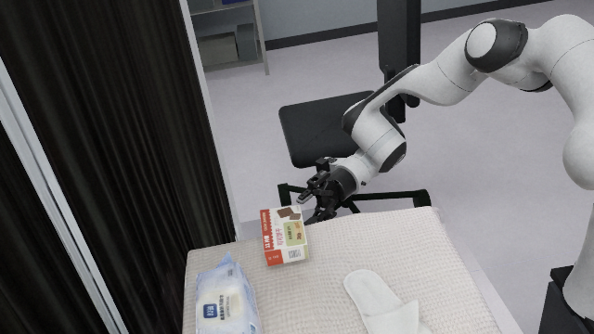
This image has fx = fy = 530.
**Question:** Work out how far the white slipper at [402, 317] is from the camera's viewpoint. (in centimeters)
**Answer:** 98.6 centimeters

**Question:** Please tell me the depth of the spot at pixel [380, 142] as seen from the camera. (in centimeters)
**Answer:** 128.3 centimeters

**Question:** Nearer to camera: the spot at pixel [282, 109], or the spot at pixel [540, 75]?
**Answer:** the spot at pixel [540, 75]

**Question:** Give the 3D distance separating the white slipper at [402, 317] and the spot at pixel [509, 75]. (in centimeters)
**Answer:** 50.3 centimeters

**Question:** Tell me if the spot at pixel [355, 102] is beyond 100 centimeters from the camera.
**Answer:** yes

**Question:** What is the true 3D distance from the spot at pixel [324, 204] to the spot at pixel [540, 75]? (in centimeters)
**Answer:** 56.2 centimeters

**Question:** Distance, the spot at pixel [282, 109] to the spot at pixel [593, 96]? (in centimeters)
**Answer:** 152.1 centimeters

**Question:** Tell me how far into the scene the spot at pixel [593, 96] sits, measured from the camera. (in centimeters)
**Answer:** 81.4 centimeters

